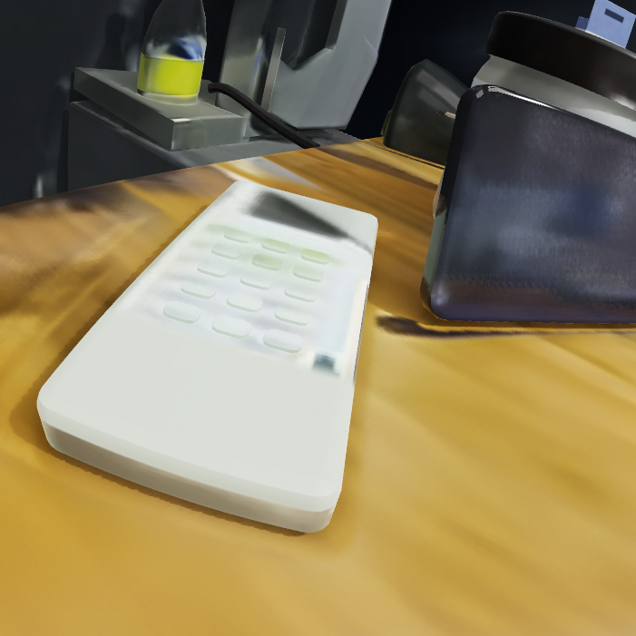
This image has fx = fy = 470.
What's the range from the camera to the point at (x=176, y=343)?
Around 4.0 inches
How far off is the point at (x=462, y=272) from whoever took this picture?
Around 5.8 inches
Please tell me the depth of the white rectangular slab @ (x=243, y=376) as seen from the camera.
Around 3.8 inches
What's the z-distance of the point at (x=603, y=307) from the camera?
Around 6.6 inches
